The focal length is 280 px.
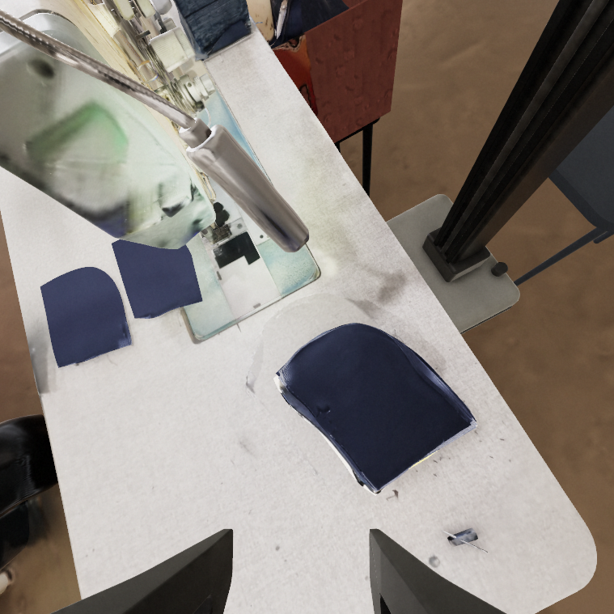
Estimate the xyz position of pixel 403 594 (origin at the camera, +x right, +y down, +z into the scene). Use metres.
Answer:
(0.017, 0.051, 0.044)

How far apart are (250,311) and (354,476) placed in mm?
221

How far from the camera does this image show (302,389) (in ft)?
0.824

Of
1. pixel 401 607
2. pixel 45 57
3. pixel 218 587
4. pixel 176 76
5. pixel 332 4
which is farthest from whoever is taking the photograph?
pixel 332 4

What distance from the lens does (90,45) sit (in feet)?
0.531

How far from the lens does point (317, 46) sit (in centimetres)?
58.5

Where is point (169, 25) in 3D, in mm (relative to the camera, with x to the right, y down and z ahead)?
(-185, -388, 419)

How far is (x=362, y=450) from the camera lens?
22.7 centimetres

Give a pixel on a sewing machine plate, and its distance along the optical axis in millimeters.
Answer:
[251, 289], 365 millimeters

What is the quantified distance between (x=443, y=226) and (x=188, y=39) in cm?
66.9

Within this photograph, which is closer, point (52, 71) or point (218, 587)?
point (218, 587)

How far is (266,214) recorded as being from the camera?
178 millimetres

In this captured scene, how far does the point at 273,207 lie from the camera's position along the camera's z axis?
0.583 feet

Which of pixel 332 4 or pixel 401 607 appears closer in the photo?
pixel 401 607

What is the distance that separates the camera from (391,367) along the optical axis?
24.0 centimetres

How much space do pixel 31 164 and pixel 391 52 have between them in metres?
0.783

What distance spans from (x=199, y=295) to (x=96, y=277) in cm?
16.6

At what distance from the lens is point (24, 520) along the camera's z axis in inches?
45.06
